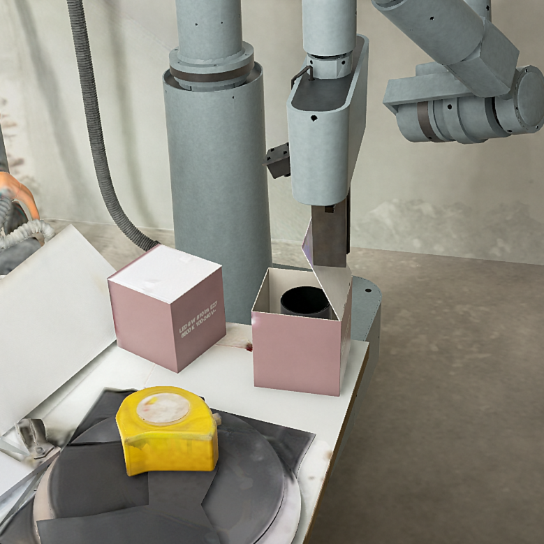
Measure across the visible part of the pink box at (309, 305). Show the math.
True size ≈ 9.7 cm
Edges: (254, 303), (351, 307)
Size in pixels = √((351 − 254)² + (307 − 303)²) = 97 px
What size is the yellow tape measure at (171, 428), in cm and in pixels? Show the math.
True size ≈ 8.7 cm
Edges: (119, 432), (217, 426)
Size in pixels = √((217 − 119)² + (432 − 426)²) = 98 px
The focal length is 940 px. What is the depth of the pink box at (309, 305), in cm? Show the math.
Depth = focal length × true size ÷ size in pixels = 940 × 9.7 ÷ 97 = 94.0 cm
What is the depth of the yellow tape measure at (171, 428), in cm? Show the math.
Depth = focal length × true size ÷ size in pixels = 940 × 8.7 ÷ 98 = 83.4 cm
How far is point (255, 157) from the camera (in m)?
1.532
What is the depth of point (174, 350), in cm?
97.7
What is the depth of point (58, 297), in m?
1.033
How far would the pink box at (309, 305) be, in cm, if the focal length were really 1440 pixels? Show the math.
Depth = focal length × true size ÷ size in pixels = 1440 × 9.7 ÷ 97 = 144.0 cm
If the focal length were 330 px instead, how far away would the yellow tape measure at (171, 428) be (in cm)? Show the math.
Depth = focal length × true size ÷ size in pixels = 330 × 8.7 ÷ 98 = 29.3 cm
